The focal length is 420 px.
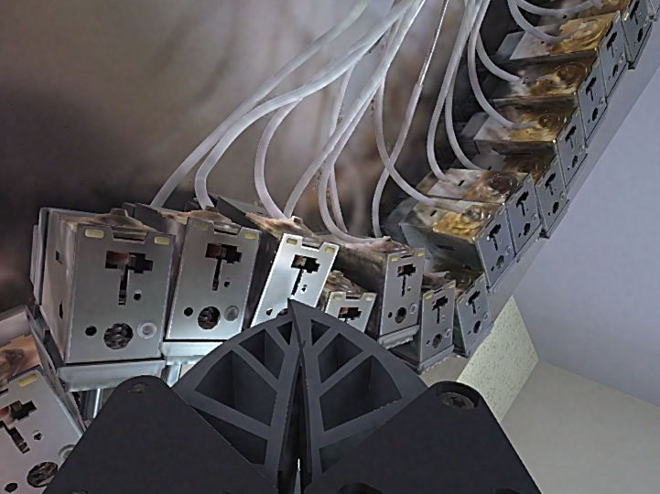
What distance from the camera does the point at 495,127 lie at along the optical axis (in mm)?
244

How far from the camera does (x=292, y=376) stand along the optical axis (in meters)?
0.07

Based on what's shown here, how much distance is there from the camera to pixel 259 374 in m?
0.07

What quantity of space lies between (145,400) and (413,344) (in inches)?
5.66

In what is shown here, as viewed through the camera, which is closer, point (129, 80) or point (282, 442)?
point (282, 442)

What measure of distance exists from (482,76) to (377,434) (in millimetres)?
267

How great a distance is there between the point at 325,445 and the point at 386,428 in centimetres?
1.2

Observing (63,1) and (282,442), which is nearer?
(282,442)

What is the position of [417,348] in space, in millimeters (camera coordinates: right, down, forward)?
(37, 44, 181)

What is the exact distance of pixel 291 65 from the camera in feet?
0.49

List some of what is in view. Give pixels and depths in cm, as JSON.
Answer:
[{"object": "box-shaped module", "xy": [525, 235], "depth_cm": 21.9}]

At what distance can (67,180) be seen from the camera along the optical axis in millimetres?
141

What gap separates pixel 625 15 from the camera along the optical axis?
0.23 metres

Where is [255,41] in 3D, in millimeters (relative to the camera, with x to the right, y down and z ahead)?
(-31, -82, 178)

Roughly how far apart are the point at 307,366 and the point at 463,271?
144 mm

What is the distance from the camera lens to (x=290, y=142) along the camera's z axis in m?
0.20

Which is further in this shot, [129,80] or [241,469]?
[129,80]

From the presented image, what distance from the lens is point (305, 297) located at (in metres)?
0.13
